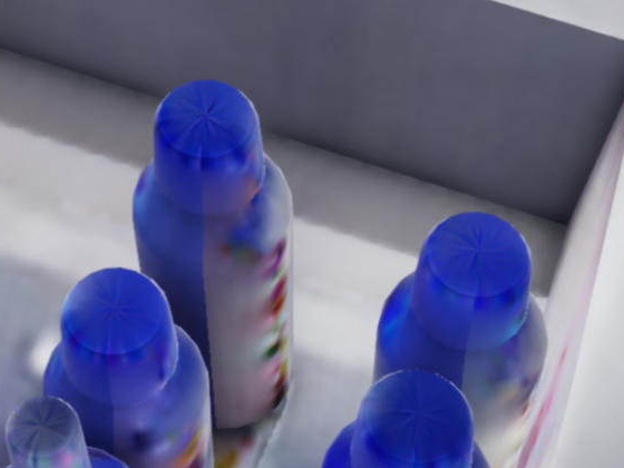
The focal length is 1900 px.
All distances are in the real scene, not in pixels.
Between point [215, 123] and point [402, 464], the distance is 2.2 inches.
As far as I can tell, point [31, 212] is 13.9 inches from the camera.
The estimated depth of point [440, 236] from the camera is 10.1 inches.
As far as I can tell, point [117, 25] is 14.0 inches from the camera.
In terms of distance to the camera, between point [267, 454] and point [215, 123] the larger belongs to point [267, 454].
